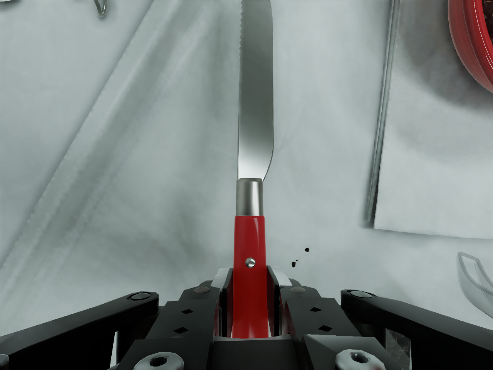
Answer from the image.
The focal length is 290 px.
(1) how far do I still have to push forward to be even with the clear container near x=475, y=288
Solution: 2.2 centimetres.
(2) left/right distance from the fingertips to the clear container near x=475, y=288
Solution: Right 12.4 centimetres.
